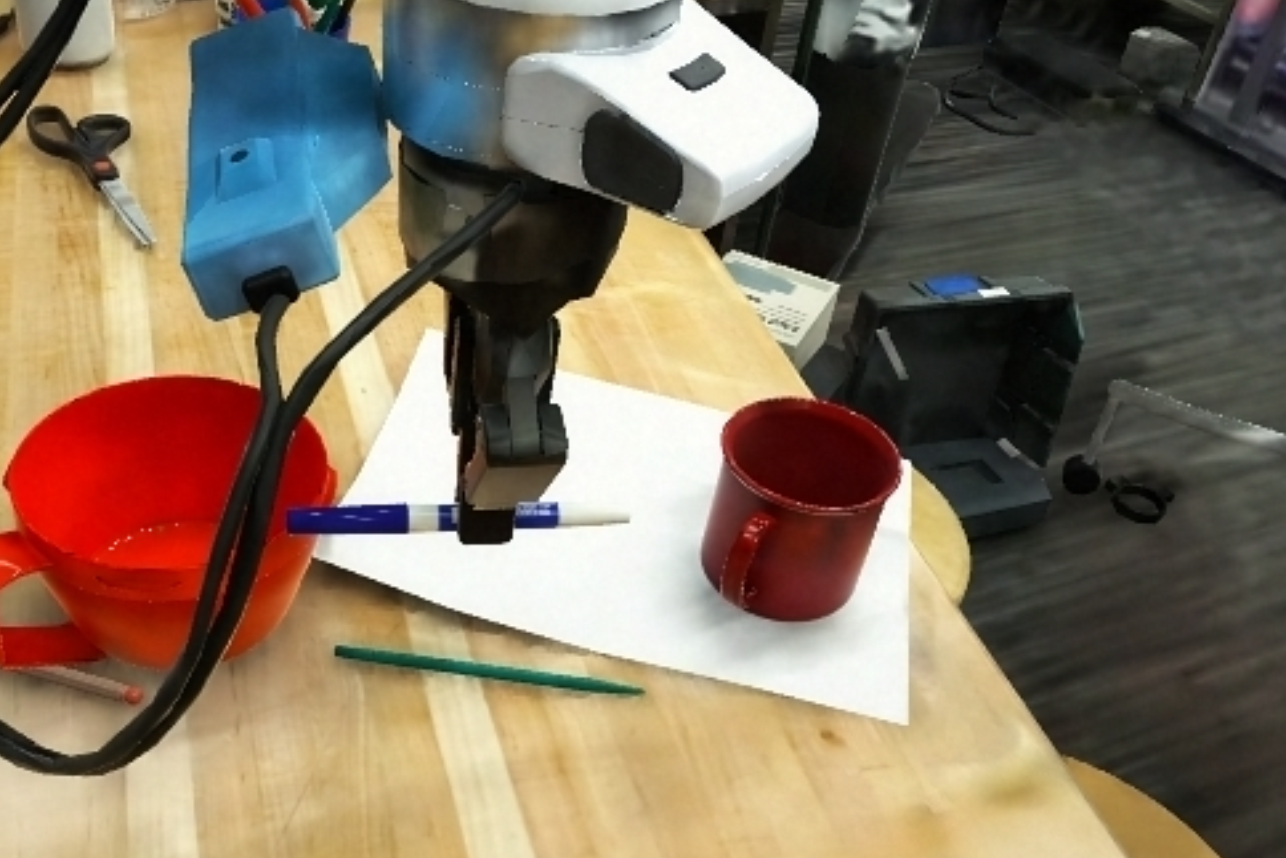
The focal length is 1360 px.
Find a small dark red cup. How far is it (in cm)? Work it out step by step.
Pixel: (777, 514)
Edges: (770, 618), (824, 401)
Apparent size = sqrt((824 - 770)^2 + (618 - 401)^2) = 224 px
Actual size: about 11.4 cm
Depth = focal length * actual size / apparent size = 1360 * 11.4 / 224 = 69.2 cm
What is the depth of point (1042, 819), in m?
0.602
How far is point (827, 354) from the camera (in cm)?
227.7
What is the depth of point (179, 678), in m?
0.342
